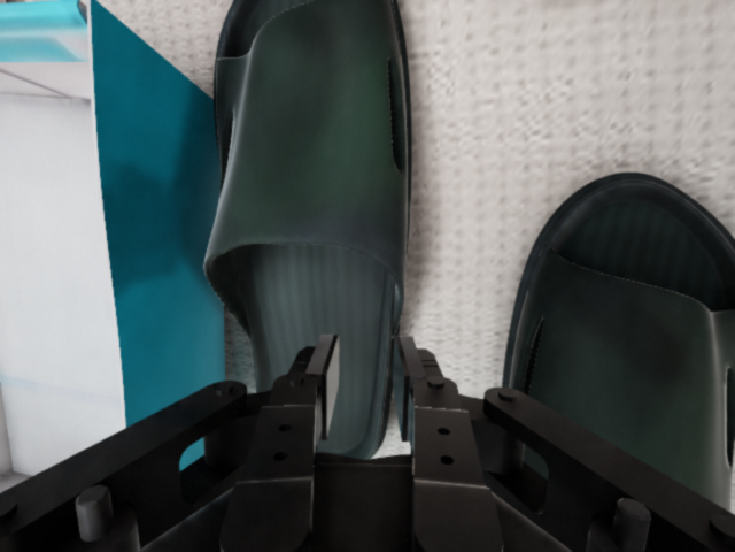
depth to the spot at pixel column 46, row 288	301 mm
distance the spot at pixel column 46, row 288 to the spot at pixel column 325, row 467	323 mm
the spot at pixel column 633, row 9 z-depth	197 mm
camera distance difference the spot at pixel column 453, row 2 vs the spot at pixel column 325, row 467	132 mm
the spot at pixel column 184, row 43 range from camera	245 mm
the spot at pixel column 453, row 2 ↔ the spot at pixel column 162, row 161 distance	171 mm
